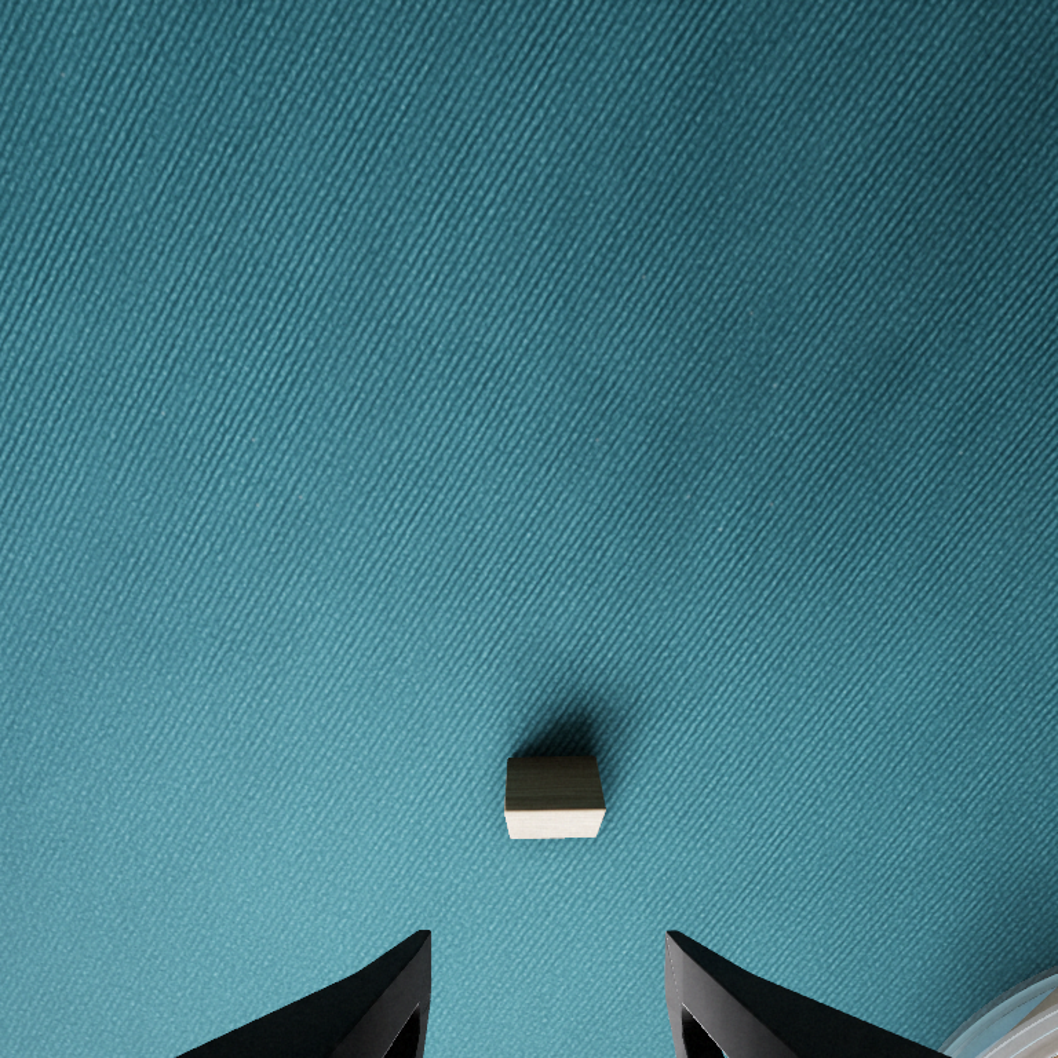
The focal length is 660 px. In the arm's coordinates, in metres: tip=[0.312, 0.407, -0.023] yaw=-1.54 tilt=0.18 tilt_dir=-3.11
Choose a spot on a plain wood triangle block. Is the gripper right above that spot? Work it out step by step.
Plain wood triangle block: pixel (531, 798)
Going straight down, the gripper lands at: (543, 820)
Offset right in the image ≈ -0.003 m
Offset up in the image ≈ 0.007 m
Image right, in the arm's axes = (cos(yaw), sin(yaw)) = (cos(-1.54), sin(-1.54)) = (0.031, -1.000)
Image up, in the arm's axes = (-sin(yaw), cos(yaw)) = (1.000, 0.031)
Move = offset right × image right + offset up × image up = -0.003 × (0.031, -1.000) + 0.007 × (1.000, 0.031) = (0.007, 0.003) m
Target = tip + move = (0.312, 0.407) + (0.007, 0.003) = (0.319, 0.410) m
Distance to move = √(0.007² + 0.003²) = 0.008 m
Lined up (within 0.02 m)? 0.008 < 0.02, so yes
